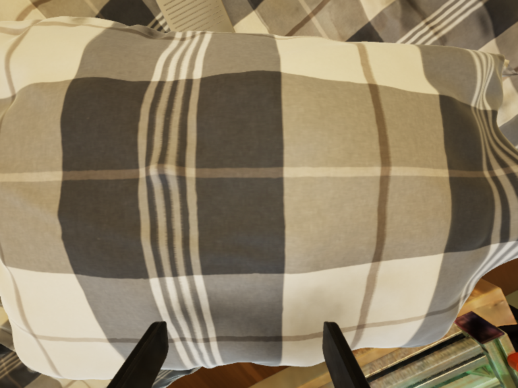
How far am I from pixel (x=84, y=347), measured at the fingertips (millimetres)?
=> about 178 mm
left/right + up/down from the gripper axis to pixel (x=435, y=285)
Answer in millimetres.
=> right by 180 mm / down by 21 mm
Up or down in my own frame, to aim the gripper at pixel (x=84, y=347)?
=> down
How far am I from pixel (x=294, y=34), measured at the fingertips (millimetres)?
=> about 438 mm
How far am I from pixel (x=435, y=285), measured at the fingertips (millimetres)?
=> about 189 mm
